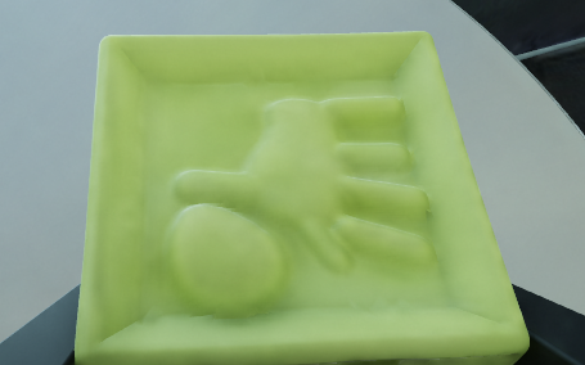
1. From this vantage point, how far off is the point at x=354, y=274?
It's about 90 mm away.
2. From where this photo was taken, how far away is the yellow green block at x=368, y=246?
The yellow green block at x=368, y=246 sits about 91 mm away.
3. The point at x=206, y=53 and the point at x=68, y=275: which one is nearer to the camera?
The point at x=206, y=53 is the nearer one.
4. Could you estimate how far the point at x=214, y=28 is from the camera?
486 mm, roughly.
